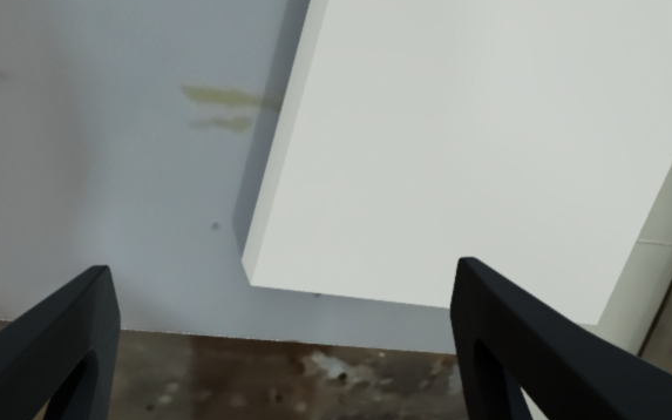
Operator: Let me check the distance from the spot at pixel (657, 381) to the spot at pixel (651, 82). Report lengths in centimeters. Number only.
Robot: 16.6
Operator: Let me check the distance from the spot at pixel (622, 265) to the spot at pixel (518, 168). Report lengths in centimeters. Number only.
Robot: 6.6
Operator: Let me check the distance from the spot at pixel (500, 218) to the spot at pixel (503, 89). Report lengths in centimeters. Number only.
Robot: 4.4
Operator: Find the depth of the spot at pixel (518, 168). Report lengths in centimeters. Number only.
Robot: 20.6
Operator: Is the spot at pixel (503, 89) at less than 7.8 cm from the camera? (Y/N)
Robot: N
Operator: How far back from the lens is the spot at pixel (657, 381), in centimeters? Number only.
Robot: 7.0
